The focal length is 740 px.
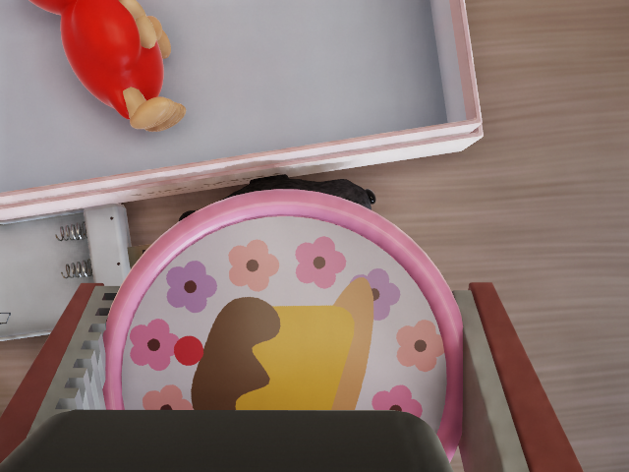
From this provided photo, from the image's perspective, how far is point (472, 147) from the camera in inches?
11.53

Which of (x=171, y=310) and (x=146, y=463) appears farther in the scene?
(x=171, y=310)

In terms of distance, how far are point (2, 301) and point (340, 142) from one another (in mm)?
161

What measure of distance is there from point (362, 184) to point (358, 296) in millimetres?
188

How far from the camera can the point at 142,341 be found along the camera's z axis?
11.1 cm

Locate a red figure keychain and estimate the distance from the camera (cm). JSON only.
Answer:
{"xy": [116, 29], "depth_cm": 25.2}

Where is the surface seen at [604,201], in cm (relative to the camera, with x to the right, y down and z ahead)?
(11.4, -1.4, 29.0)

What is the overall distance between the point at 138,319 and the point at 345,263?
32 mm

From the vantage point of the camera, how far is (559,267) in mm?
292

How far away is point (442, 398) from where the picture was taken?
111mm

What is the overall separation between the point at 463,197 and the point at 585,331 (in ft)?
0.235

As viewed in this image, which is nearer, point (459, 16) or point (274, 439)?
point (274, 439)

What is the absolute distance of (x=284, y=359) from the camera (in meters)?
0.111

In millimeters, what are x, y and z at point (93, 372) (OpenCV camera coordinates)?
(-31, 19, 104)

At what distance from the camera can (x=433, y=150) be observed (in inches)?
10.63

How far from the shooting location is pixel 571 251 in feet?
0.956

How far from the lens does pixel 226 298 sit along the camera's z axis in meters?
0.111

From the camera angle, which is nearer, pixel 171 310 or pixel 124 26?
pixel 171 310

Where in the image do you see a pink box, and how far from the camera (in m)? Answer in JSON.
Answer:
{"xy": [306, 168], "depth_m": 0.265}
